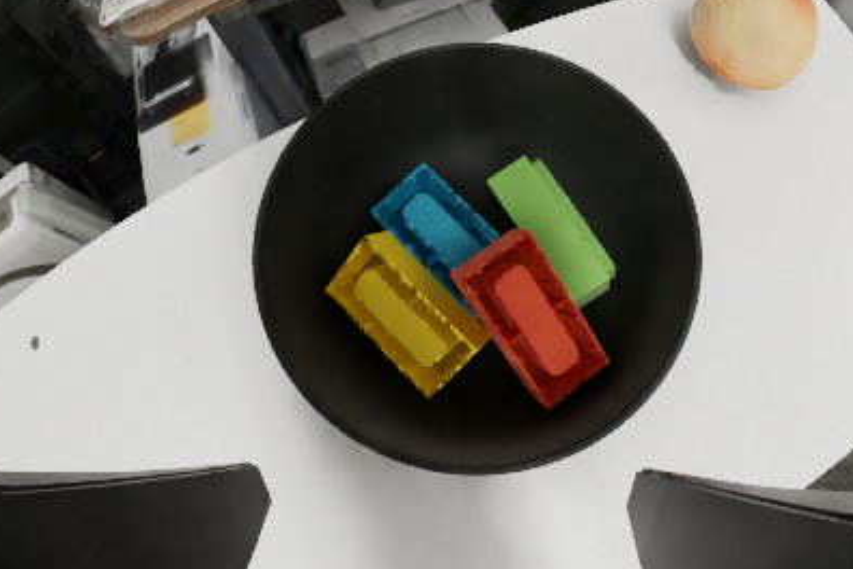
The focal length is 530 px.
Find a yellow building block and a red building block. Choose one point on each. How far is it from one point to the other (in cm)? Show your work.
Yellow building block: pixel (380, 268), depth: about 21.2 cm
Red building block: pixel (528, 304), depth: about 19.5 cm
Offset in the image plane: about 6.1 cm
Depth offset = 21.2 - 19.5 = 1.7 cm
Straight-line distance = sqrt(offset in the image plane^2 + depth offset^2) = sqrt(6.1^2 + 1.7^2) = 6.3 cm
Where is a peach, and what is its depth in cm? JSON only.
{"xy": [761, 33], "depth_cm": 21.4}
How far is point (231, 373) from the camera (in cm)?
23.8
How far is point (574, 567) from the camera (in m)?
0.22
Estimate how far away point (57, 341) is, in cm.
23.9
